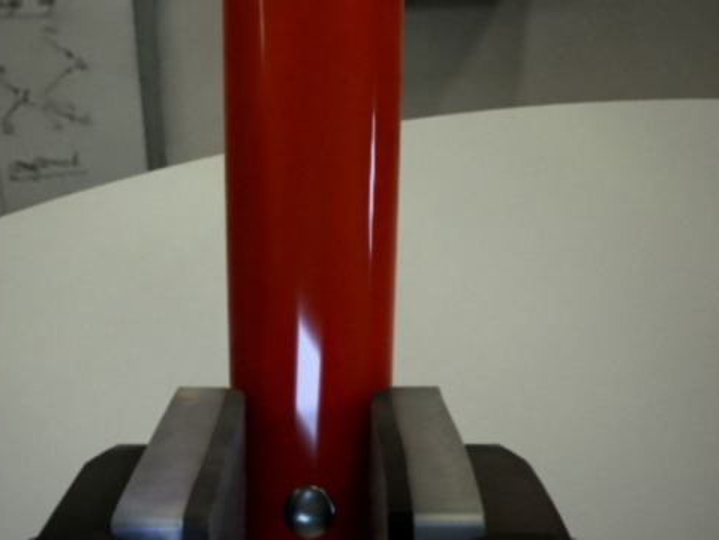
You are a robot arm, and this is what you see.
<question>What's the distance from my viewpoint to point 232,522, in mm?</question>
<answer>91</answer>
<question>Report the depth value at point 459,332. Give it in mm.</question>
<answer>341</answer>
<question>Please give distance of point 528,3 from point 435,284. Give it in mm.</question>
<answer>901</answer>
